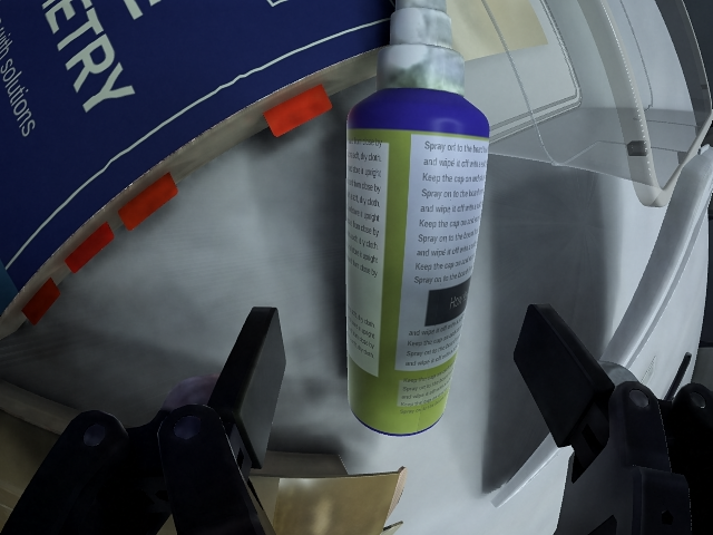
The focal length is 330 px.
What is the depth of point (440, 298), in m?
0.11
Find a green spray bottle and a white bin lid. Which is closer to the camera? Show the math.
Green spray bottle: pixel (407, 268), depth ≈ 10.3 cm
White bin lid: pixel (677, 254), depth ≈ 7.4 cm
Compare the depths: 7.4 < 10.3
Closer: white bin lid
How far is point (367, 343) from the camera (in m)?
0.12
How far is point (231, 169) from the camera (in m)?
0.13
